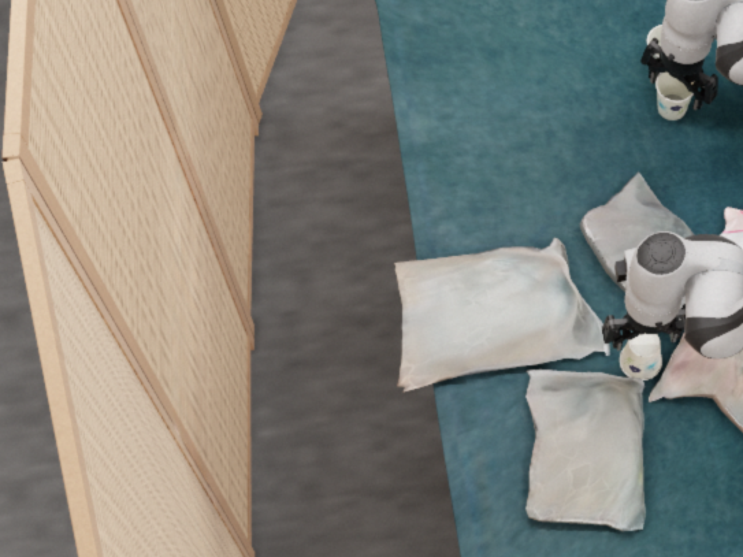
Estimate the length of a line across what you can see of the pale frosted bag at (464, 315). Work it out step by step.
Real size ≈ 30.7 cm
Opposite edges: (402, 327), (580, 295)
Size in the image = sqrt((580 - 402)^2 + (327 - 295)^2) = 181 px
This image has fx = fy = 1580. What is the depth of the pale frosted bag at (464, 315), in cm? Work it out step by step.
Depth = focal length * real size / size in the image = 1580 * 30.7 / 181 = 268.0 cm
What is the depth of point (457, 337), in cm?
266.5
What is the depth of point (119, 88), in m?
2.24
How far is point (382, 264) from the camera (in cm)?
355.0
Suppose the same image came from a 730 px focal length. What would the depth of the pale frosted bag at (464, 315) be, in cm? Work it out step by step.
Depth = focal length * real size / size in the image = 730 * 30.7 / 181 = 123.8 cm
